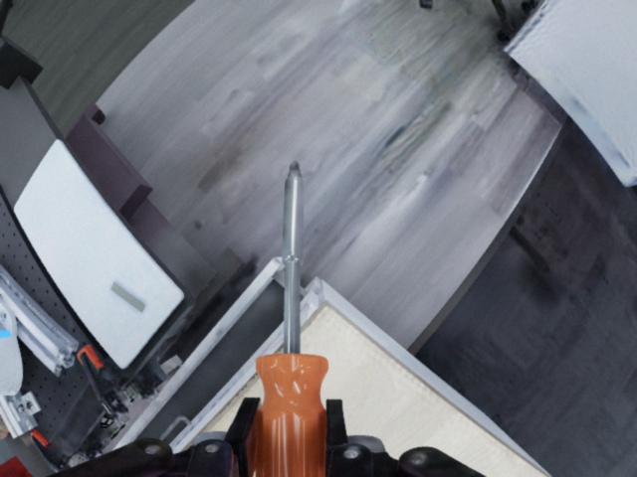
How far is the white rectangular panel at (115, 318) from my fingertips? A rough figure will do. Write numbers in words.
thirty-six centimetres
